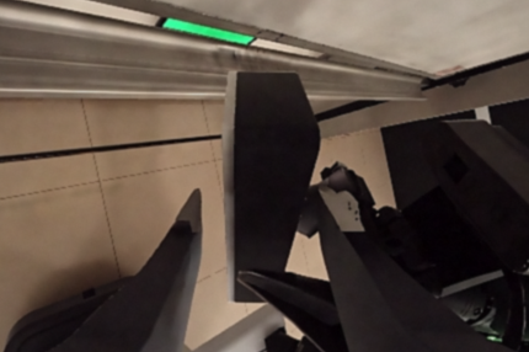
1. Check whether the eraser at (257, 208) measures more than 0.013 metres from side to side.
yes
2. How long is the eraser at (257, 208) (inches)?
Estimated 3.4 inches.
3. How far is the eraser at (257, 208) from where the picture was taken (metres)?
That's 0.091 metres.
